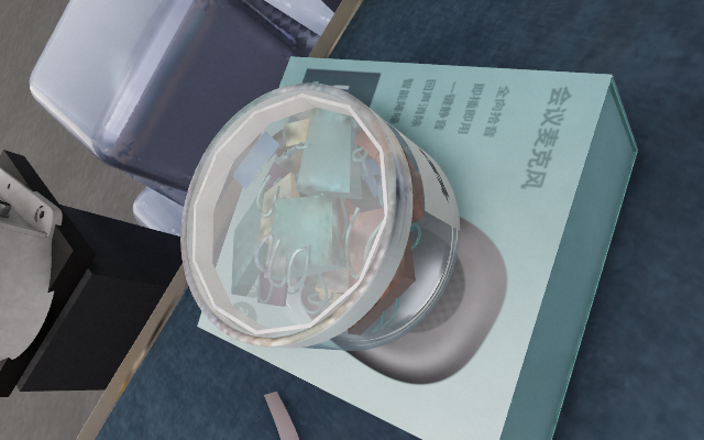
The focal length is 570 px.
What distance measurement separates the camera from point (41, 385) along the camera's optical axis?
0.564 m

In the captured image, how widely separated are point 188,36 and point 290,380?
326mm

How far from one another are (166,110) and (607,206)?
0.410m

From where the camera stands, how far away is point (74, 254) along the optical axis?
0.520m

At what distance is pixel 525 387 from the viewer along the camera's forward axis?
0.238 metres

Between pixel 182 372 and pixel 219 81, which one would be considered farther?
pixel 219 81

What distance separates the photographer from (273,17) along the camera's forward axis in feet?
2.080

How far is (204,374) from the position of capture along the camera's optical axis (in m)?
0.430

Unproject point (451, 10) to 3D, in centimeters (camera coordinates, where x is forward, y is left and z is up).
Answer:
(38.9, -6.8, 14.3)

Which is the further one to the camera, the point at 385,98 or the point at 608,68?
the point at 608,68

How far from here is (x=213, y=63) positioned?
21.76 inches

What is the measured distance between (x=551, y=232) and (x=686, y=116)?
132mm

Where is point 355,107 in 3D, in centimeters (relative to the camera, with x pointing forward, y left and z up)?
(21.0, -0.1, 4.1)

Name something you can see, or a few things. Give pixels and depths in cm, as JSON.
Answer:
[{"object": "pink strip", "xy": [276, 405], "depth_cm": 38.2}, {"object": "clear round jar", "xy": [431, 240], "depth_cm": 21.8}]

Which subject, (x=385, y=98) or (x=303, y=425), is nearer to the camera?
(x=385, y=98)

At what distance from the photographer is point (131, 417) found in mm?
460

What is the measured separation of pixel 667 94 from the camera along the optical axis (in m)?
0.305

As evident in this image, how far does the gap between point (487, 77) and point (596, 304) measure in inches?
5.27
